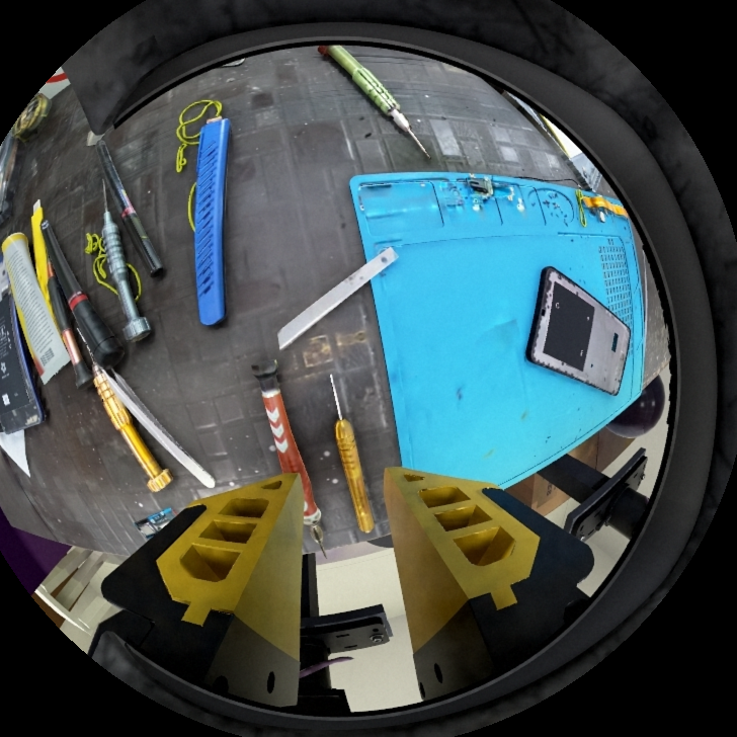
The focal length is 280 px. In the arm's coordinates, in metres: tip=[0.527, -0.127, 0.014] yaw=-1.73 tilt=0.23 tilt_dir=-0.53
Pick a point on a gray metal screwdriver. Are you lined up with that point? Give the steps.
Gray metal screwdriver: at (132, 329)
Where the gripper would land: (329, 413)
Gap right in the picture ≈ -0.110 m
Gap up in the picture ≈ 0.058 m
Picture right, in the arm's axes = (cos(yaw), sin(yaw)) = (cos(-1.73), sin(-1.73)) = (-0.159, -0.987)
Picture up, in the arm's axes = (-sin(yaw), cos(yaw)) = (0.987, -0.159)
Move = gap right × picture right + gap up × picture up = -0.110 × (-0.159, -0.987) + 0.058 × (0.987, -0.159) = (0.075, 0.099) m
Target = tip + move = (0.527, -0.127) + (0.075, 0.099) = (0.602, -0.028) m
Length of the move = √(0.075² + 0.099²) = 0.124 m
Lined up (within 0.02 m)? 0.124 ≥ 0.02, so no
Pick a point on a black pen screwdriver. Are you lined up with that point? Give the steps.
Black pen screwdriver: at (144, 248)
Where the gripper would land: (329, 413)
Gap right in the picture ≈ -0.104 m
Gap up in the picture ≈ 0.105 m
Picture right, in the arm's axes = (cos(yaw), sin(yaw)) = (cos(-1.73), sin(-1.73)) = (-0.159, -0.987)
Picture up, in the arm's axes = (-sin(yaw), cos(yaw)) = (0.987, -0.159)
Move = gap right × picture right + gap up × picture up = -0.104 × (-0.159, -0.987) + 0.105 × (0.987, -0.159) = (0.120, 0.086) m
Target = tip + move = (0.527, -0.127) + (0.120, 0.086) = (0.647, -0.041) m
Length of the move = √(0.120² + 0.086²) = 0.148 m
Lined up (within 0.02 m)? 0.148 ≥ 0.02, so no
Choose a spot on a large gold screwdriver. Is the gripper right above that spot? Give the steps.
Large gold screwdriver: at (141, 452)
Where the gripper would land: (329, 413)
Gap right in the picture ≈ -0.124 m
Gap up in the picture ≈ -0.019 m
Picture right, in the arm's axes = (cos(yaw), sin(yaw)) = (cos(-1.73), sin(-1.73)) = (-0.159, -0.987)
Picture up, in the arm's axes = (-sin(yaw), cos(yaw)) = (0.987, -0.159)
Move = gap right × picture right + gap up × picture up = -0.124 × (-0.159, -0.987) + (-0.019) × (0.987, -0.159) = (0.001, 0.125) m
Target = tip + move = (0.527, -0.127) + (0.001, 0.125) = (0.528, -0.002) m
Length of the move = √(0.001² + 0.125²) = 0.125 m
Lined up (within 0.02 m)? 0.125 ≥ 0.02, so no
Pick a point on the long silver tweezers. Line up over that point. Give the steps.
Long silver tweezers: at (128, 398)
Where the gripper would land: (329, 413)
Gap right in the picture ≈ -0.127 m
Gap up in the picture ≈ 0.016 m
Picture right, in the arm's axes = (cos(yaw), sin(yaw)) = (cos(-1.73), sin(-1.73)) = (-0.159, -0.987)
Picture up, in the arm's axes = (-sin(yaw), cos(yaw)) = (0.987, -0.159)
Move = gap right × picture right + gap up × picture up = -0.127 × (-0.159, -0.987) + 0.016 × (0.987, -0.159) = (0.036, 0.123) m
Target = tip + move = (0.527, -0.127) + (0.036, 0.123) = (0.563, -0.004) m
Length of the move = √(0.036² + 0.123²) = 0.128 m
Lined up to begin with (within 0.02 m)? 0.128 ≥ 0.02, so no
